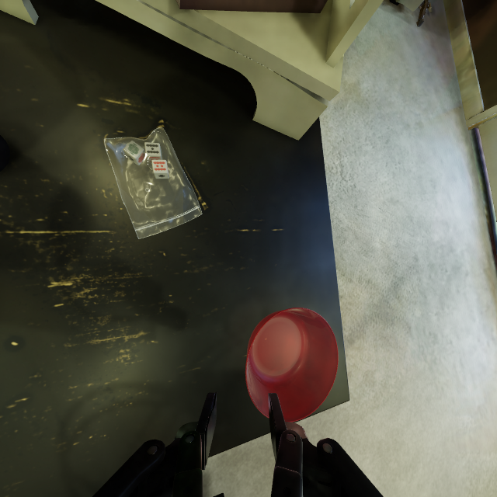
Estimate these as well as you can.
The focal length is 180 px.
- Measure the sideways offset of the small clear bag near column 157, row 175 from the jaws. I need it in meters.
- left 0.099 m
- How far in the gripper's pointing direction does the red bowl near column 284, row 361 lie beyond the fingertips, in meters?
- 0.109 m
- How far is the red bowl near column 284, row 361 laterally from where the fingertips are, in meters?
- right 0.054 m
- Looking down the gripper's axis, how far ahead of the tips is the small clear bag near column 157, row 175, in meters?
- 0.037 m
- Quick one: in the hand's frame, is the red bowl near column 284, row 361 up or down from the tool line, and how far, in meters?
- down 0.018 m
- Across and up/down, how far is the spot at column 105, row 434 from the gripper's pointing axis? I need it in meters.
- left 0.140 m and down 0.058 m
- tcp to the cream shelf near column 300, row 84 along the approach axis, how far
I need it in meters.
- 0.033 m
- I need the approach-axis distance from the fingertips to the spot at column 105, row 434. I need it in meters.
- 0.045 m
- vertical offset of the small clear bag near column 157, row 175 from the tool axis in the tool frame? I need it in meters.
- up 0.213 m
